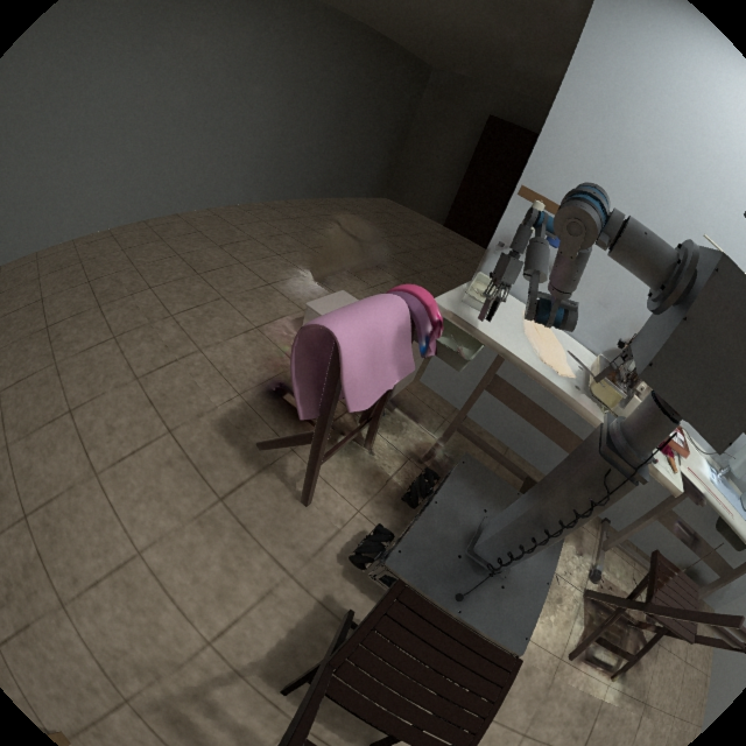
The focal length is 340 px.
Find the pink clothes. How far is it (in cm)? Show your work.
Location: (367, 321)
Edges: (347, 305), (381, 395)
Span in pixels = sqrt((381 - 347)^2 + (395 - 305)^2) = 96 px
Actual span: about 23.5 cm
Distance from the camera = focal length * actual span / span in pixels = 340 * 23.5 / 96 = 83.2 cm
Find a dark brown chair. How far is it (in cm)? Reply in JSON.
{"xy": [309, 484], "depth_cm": 112.5}
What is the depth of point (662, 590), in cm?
77.8
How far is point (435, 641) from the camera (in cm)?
59.4
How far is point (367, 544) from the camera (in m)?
1.056
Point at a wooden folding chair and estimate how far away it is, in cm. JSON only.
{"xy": [664, 576], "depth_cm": 82.8}
